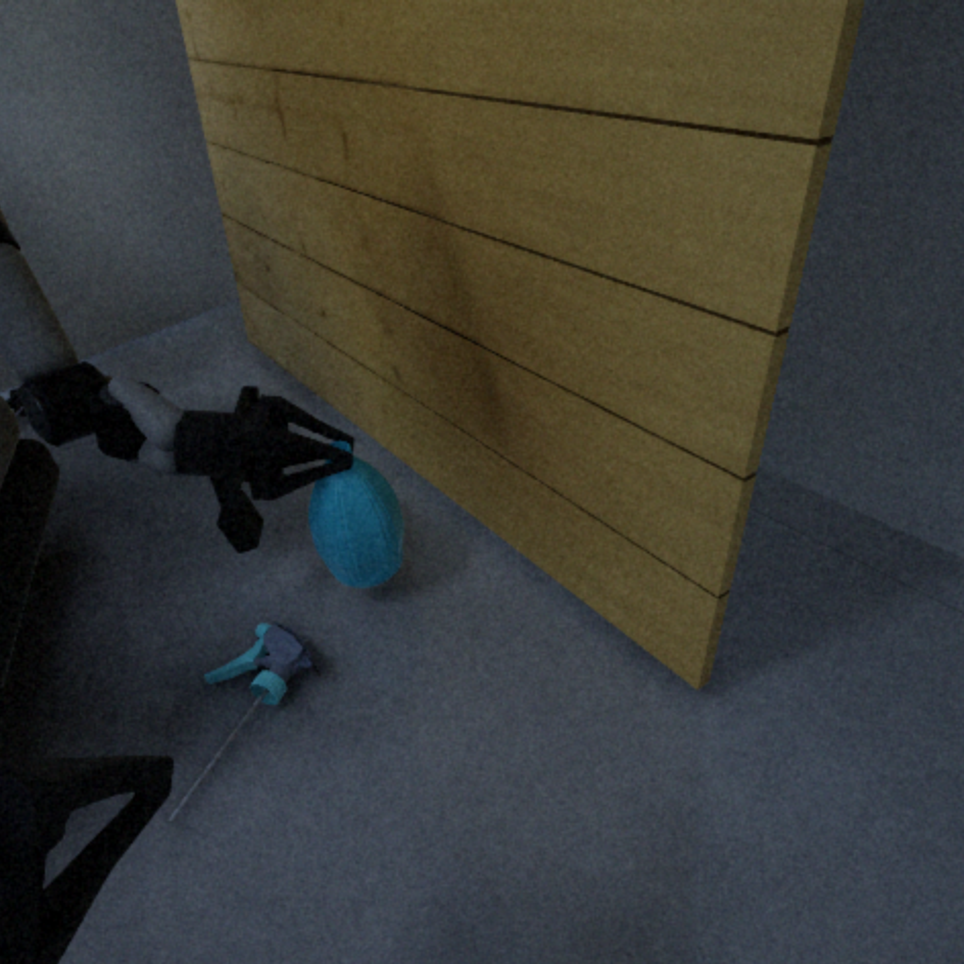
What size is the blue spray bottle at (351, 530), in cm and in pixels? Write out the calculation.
Actual span ≈ 8.9 cm
Edges: (318, 553), (398, 500)
Span in pixels = √((398 − 318)² + (553 − 500)²) = 96 px
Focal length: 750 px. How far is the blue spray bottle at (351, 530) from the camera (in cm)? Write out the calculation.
Distance from the camera = focal length × actual span / span in pixels = 750 × 8.9 / 96 = 69.5 cm
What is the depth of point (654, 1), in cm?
40.5
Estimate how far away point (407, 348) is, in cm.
77.8
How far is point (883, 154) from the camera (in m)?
0.587
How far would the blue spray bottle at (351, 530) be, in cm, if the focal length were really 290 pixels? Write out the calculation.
Distance from the camera = focal length × actual span / span in pixels = 290 × 8.9 / 96 = 26.9 cm
